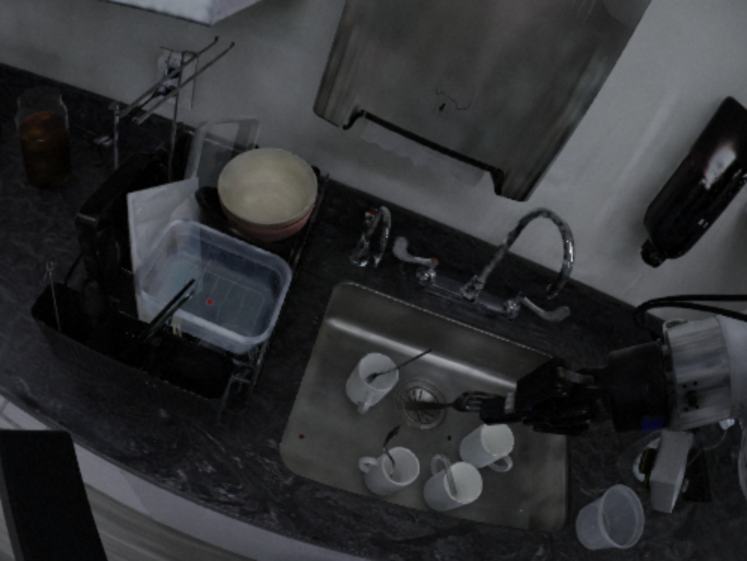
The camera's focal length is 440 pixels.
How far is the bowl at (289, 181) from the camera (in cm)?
67.6
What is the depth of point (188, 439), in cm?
53.5
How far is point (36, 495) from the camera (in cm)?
12.5
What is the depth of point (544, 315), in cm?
80.8
